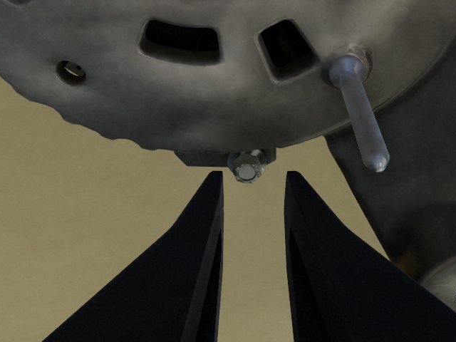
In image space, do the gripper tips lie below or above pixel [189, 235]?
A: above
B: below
A
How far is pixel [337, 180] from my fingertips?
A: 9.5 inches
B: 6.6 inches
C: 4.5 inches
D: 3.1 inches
B
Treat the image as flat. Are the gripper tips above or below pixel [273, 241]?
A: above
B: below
A
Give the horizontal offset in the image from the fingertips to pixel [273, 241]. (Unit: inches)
right: 0.7 inches
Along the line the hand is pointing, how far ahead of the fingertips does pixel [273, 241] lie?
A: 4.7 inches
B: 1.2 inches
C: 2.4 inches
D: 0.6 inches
A
